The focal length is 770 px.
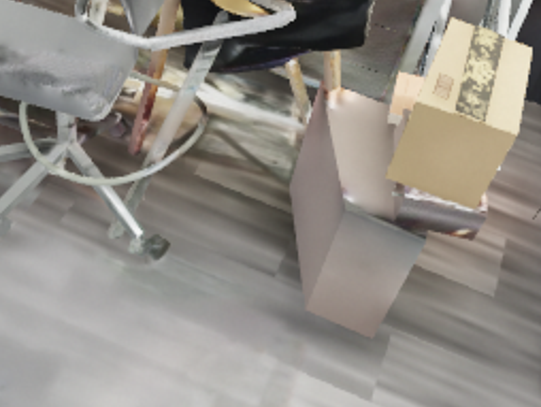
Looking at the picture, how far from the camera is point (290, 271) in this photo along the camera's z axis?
2.258 meters

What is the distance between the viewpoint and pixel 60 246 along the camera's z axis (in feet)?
7.125

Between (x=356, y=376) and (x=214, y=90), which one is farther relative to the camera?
(x=214, y=90)

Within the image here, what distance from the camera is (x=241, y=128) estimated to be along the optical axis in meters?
2.599

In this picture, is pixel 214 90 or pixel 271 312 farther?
pixel 214 90

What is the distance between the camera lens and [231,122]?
2610 millimetres

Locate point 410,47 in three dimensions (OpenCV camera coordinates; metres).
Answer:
(0.421, -0.469, 2.321)

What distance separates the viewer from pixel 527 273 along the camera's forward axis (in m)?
2.416

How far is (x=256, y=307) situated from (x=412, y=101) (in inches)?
27.88

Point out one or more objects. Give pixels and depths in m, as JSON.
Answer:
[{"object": "cardboard box", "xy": [463, 82], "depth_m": 1.654}]

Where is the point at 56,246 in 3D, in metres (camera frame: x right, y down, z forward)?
(-0.603, 0.120, 2.169)

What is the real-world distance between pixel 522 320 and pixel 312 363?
2.234 ft

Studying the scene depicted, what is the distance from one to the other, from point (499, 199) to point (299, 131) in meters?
0.716

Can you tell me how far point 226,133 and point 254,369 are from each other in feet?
2.851

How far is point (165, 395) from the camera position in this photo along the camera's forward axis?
76.55 inches

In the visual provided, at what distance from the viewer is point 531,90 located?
2.923 metres

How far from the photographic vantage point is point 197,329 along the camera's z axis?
208.1 cm
